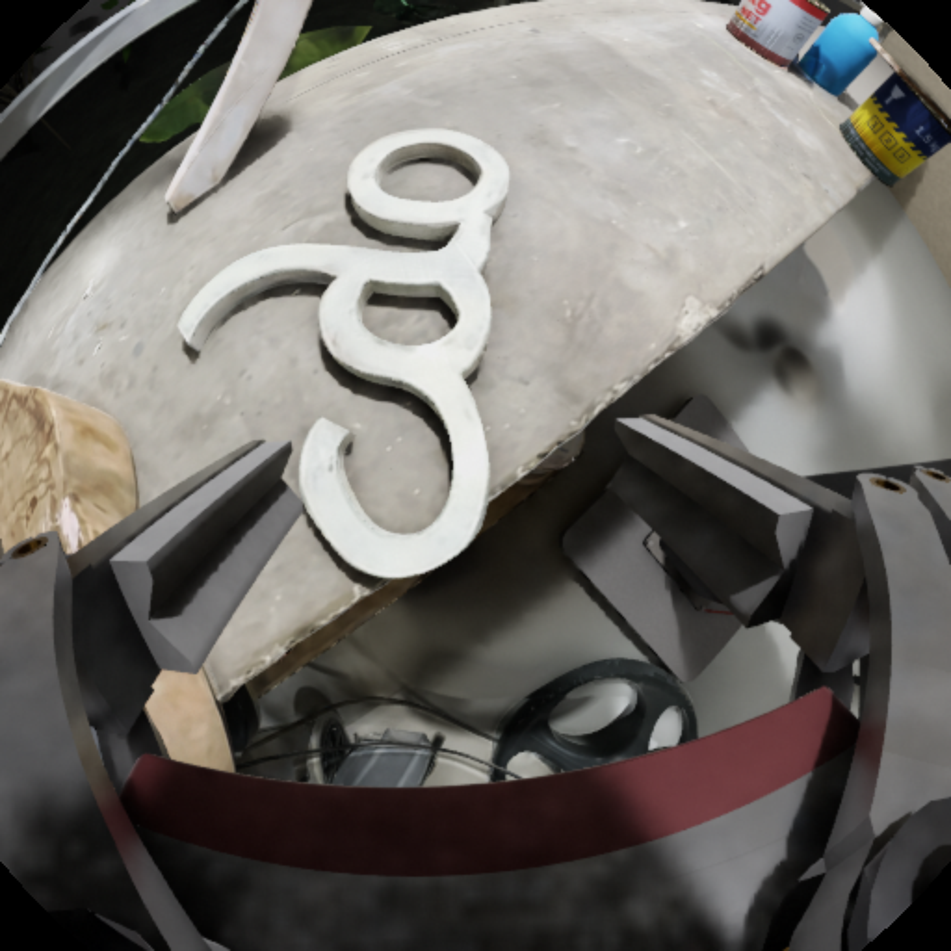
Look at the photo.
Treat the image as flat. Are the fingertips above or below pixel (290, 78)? below
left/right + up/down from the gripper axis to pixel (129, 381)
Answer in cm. left by 20.5 and up by 2.3
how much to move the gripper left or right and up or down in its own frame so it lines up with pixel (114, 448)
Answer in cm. left by 18.9 and down by 1.1
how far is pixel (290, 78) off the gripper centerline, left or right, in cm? left by 13.6
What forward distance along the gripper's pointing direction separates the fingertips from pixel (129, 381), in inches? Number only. 4.2
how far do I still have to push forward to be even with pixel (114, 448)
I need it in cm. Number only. 6.8
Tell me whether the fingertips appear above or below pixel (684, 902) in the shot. above
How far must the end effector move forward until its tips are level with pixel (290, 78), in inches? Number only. 8.5
